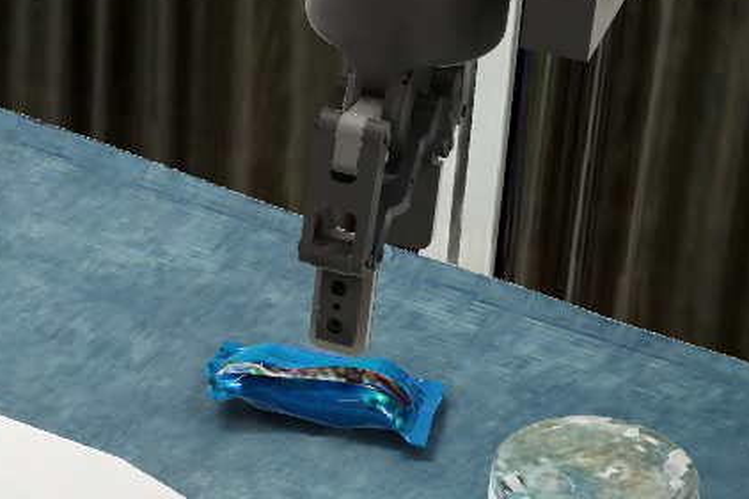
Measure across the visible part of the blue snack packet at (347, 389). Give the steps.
True size ≈ 11.7 cm
Edge pixels: (210, 358), (434, 410)
Size in the image = √((434 - 210)² + (410 - 358)²) = 230 px
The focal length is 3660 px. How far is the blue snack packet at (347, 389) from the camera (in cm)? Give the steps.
Distance from the camera = focal length × true size / size in the image = 3660 × 11.7 / 230 = 186.2 cm
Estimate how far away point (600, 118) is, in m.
2.06
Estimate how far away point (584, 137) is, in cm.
206.8
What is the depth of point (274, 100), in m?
2.15
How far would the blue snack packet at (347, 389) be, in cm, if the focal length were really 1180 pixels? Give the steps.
Distance from the camera = focal length × true size / size in the image = 1180 × 11.7 / 230 = 60.0 cm
